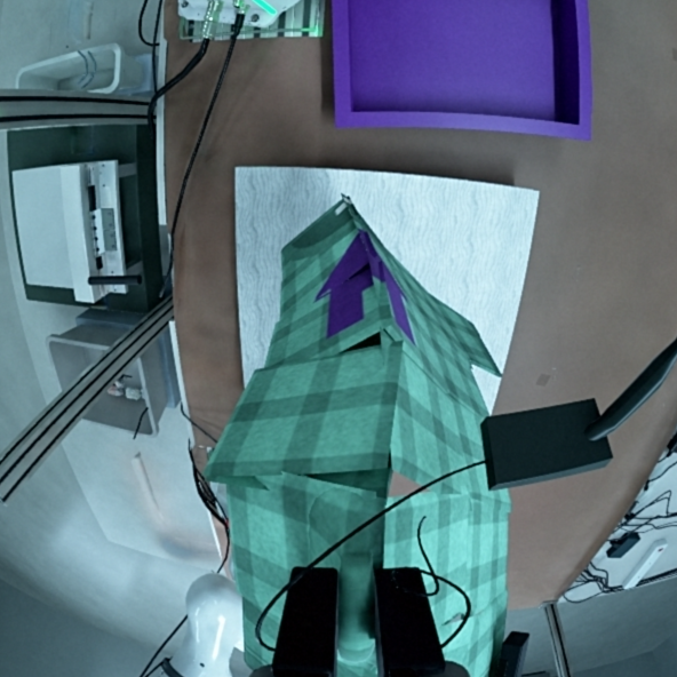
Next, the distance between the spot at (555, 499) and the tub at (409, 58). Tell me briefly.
Around 103.8 cm.
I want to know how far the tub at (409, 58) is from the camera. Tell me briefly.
Roughly 51.4 cm.
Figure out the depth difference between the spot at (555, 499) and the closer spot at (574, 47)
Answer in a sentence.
I'd say 48.4 cm.
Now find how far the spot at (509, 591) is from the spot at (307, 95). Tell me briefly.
Roughly 151.9 cm in a straight line.
